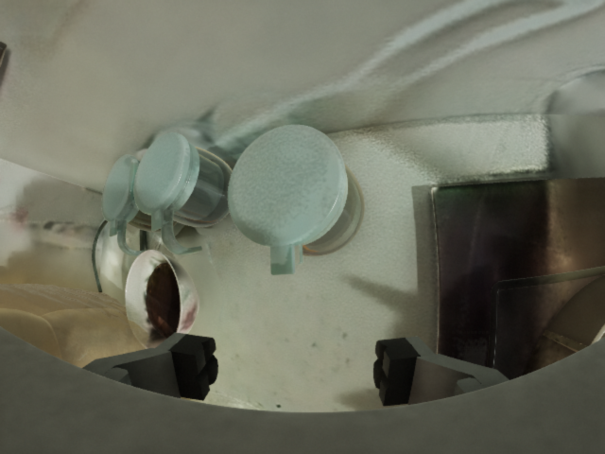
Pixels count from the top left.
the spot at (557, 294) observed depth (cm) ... 14.4
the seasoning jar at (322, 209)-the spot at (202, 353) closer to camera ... spot at (202, 353)
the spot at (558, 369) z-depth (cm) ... 3.1
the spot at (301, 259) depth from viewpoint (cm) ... 17.1
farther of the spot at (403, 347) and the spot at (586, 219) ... spot at (586, 219)
